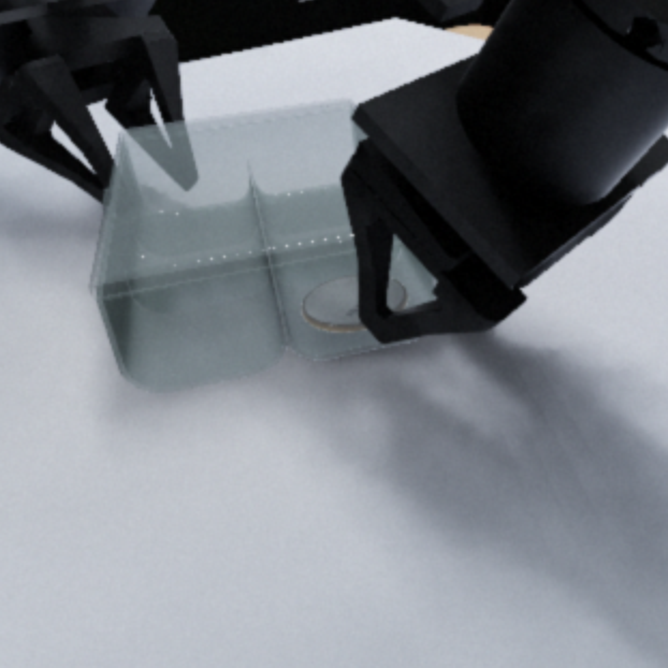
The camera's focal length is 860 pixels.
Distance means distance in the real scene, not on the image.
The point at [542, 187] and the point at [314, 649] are 0.137 metres apart.
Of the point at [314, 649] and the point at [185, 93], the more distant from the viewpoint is the point at [185, 93].
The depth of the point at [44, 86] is 0.421 metres.
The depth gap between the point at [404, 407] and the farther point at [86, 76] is 0.182 metres.
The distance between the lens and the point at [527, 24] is 0.212 metres.
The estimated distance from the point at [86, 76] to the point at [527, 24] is 0.336 metres.
